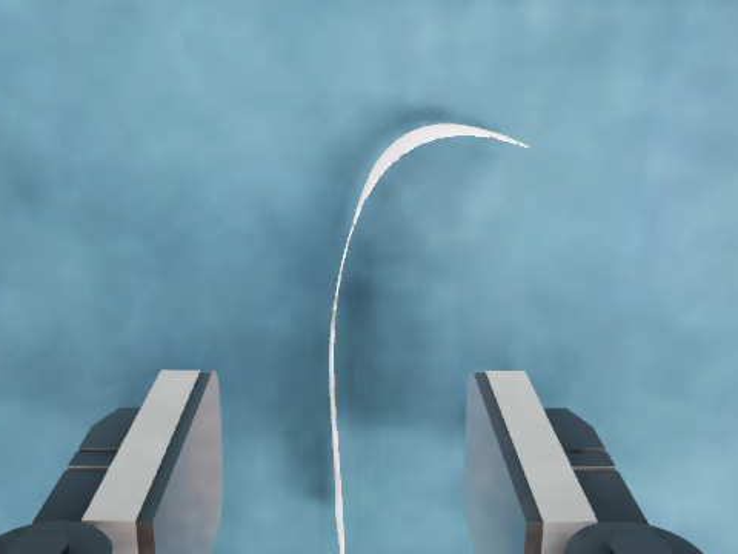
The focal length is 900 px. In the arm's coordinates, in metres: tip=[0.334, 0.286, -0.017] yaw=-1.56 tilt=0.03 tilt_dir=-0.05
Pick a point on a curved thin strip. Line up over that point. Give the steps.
Curved thin strip: pixel (412, 140)
Spot straight below the gripper: (344, 381)
Gap right in the picture: about 0.009 m
Gap up in the picture: about 0.039 m
Picture right, in the arm's axes = (cos(yaw), sin(yaw)) = (cos(-1.56), sin(-1.56)) = (0.011, -1.000)
Picture up, in the arm's axes = (-sin(yaw), cos(yaw)) = (1.000, 0.011)
Move = gap right * picture right + gap up * picture up = 0.009 * (0.011, -1.000) + 0.039 * (1.000, 0.011) = (0.039, -0.009) m
Goal = tip + move = (0.334, 0.286) + (0.039, -0.009) = (0.373, 0.277) m
Length of the move = sqrt(0.039^2 + (-0.009)^2) = 0.040 m
Already lined up (within 0.02 m)? 0.040 >= 0.02, so no
